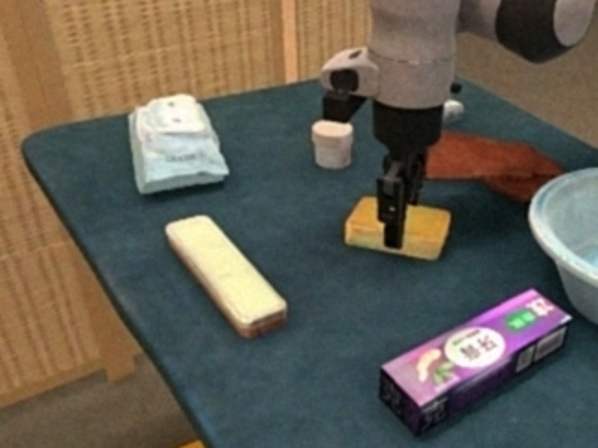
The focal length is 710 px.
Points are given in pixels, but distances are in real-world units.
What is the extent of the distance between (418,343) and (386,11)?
31.0 cm

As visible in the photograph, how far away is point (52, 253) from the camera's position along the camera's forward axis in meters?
1.545

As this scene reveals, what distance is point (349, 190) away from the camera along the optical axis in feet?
3.035

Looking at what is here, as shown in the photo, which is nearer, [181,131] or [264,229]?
[264,229]

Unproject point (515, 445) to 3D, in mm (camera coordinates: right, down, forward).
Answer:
(178, 183, 555)

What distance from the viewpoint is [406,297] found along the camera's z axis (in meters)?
0.731

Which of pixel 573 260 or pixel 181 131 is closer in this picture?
pixel 573 260

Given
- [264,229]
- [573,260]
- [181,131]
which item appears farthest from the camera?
[181,131]

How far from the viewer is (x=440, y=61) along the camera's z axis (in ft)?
2.237

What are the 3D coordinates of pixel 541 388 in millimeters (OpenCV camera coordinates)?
(219, 148, 608)

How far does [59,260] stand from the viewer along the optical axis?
156.1cm

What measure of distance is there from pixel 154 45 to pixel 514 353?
3.584ft

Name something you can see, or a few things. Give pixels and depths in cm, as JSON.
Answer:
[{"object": "light blue wipes pack", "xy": [178, 142], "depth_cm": 91.8}, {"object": "yellow sponge", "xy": [425, 236], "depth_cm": 77.9}]

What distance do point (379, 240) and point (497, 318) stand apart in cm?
20.0

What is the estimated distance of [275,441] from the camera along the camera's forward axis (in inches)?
22.77

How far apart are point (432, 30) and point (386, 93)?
0.075 meters

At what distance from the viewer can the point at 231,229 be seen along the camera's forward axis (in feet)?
2.802

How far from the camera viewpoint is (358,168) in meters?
0.976
